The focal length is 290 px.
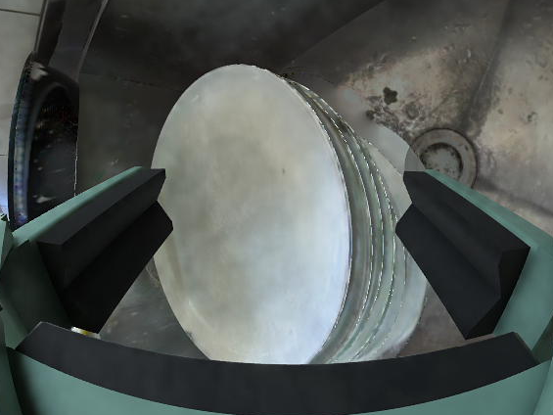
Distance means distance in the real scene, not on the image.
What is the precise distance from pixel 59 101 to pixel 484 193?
1.602 feet

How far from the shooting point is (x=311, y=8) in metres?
0.318

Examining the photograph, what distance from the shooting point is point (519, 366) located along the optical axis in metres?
0.016

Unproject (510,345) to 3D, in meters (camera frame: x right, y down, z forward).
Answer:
(0.022, 0.014, 0.019)

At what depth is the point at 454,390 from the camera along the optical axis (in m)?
0.017

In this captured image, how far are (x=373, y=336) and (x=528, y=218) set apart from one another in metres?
0.224

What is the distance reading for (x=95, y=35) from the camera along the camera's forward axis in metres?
0.261

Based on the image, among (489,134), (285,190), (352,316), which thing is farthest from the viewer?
(489,134)

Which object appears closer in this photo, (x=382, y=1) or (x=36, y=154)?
(x=36, y=154)

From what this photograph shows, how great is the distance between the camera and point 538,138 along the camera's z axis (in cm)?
21.5

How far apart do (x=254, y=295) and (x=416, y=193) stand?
0.175 m

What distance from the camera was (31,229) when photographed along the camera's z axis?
4.2 centimetres

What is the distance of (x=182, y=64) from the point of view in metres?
0.375

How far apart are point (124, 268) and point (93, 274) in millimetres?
10

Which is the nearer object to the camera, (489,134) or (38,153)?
(38,153)

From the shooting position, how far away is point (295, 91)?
0.531 ft

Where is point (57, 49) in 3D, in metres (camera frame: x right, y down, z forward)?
(-0.330, -0.226, 0.291)

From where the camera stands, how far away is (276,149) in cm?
19.3

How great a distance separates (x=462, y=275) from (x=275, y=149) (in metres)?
0.157

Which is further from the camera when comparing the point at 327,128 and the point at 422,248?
the point at 327,128

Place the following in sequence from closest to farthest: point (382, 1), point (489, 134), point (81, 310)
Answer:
point (81, 310), point (489, 134), point (382, 1)

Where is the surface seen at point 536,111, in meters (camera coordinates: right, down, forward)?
(0.290, -0.104, 0.212)

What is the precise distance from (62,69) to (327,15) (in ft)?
1.380
